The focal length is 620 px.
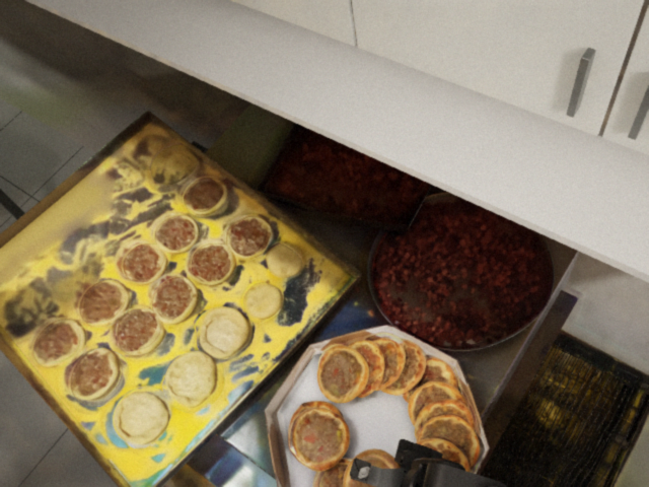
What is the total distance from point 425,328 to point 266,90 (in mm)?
520

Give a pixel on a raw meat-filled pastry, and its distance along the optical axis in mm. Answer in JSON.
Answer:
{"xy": [109, 300], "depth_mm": 1294}

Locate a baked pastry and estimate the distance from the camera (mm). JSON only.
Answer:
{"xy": [464, 437], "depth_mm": 1030}

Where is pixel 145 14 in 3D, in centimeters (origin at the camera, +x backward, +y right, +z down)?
(-112.5, -32.6, -41.6)

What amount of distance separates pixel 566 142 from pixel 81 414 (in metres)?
0.979

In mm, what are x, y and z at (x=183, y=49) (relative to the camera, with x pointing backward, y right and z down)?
(-1060, -243, -333)

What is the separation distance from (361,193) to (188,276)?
16.03 inches

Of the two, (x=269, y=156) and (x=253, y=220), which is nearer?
(x=253, y=220)

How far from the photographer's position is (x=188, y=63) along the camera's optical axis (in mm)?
1040

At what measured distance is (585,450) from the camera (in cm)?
128.4

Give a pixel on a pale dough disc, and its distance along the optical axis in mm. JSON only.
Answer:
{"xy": [202, 372], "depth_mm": 1187}

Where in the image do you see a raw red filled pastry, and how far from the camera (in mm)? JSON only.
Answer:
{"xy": [67, 346], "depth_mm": 1253}

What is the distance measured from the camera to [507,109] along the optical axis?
34.88 inches

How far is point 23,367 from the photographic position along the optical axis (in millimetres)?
1227

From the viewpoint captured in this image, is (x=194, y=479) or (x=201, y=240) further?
(x=201, y=240)

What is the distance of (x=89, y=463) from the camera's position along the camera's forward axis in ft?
7.423

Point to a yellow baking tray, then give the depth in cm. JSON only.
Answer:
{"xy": [86, 242], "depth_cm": 138.8}

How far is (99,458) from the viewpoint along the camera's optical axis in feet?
3.648

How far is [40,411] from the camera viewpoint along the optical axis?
7.867ft

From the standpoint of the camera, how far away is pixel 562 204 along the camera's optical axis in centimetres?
79.3

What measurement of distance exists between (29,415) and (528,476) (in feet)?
6.343

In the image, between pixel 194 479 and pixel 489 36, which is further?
pixel 194 479
